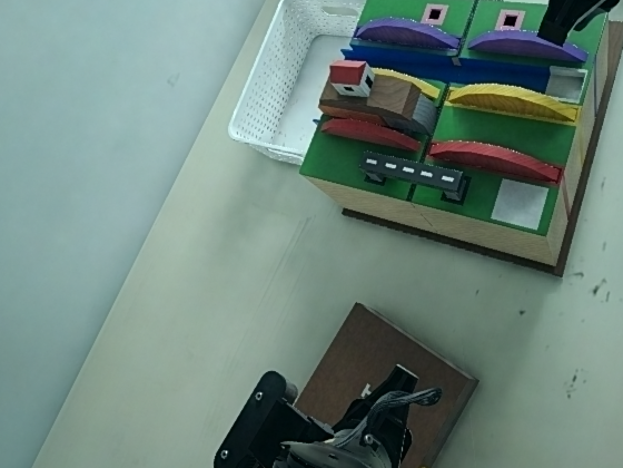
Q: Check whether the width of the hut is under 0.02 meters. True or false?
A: false
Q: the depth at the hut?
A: about 0.515 meters
